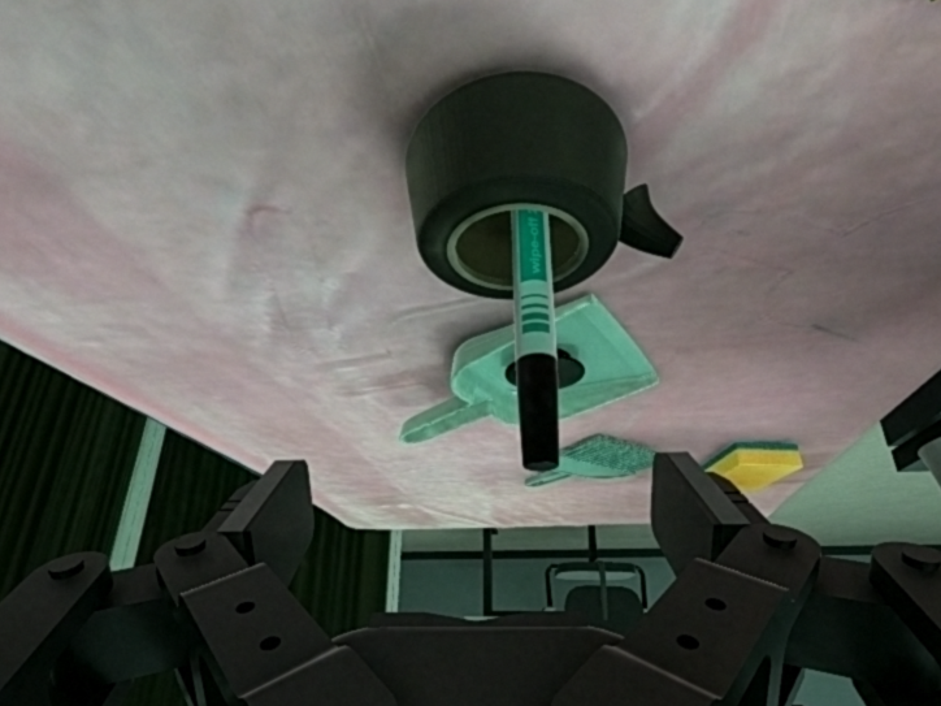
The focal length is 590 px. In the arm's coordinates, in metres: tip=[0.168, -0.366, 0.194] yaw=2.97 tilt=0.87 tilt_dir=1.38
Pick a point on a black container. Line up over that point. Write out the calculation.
Black container: pixel (463, 238)
Where the gripper would land: (479, 37)
Gap right in the image ~ -0.009 m
Gap up in the image ~ -0.094 m
Image right, in the arm's axes = (cos(yaw), sin(yaw)) = (cos(2.97), sin(2.97)) = (-0.985, 0.171)
Image up, in the arm's axes = (-sin(yaw), cos(yaw)) = (-0.171, -0.985)
Move = gap right * image right + gap up * image up = -0.009 * (-0.985, 0.171) + (-0.094) * (-0.171, -0.985) = (0.025, 0.091) m
New position = tip + move = (0.168, -0.366) + (0.025, 0.091) = (0.193, -0.275) m
Length of the move = sqrt(0.025**2 + 0.091**2) = 0.094 m
Lined up to begin with (within 0.02 m)? 0.094 >= 0.02, so no
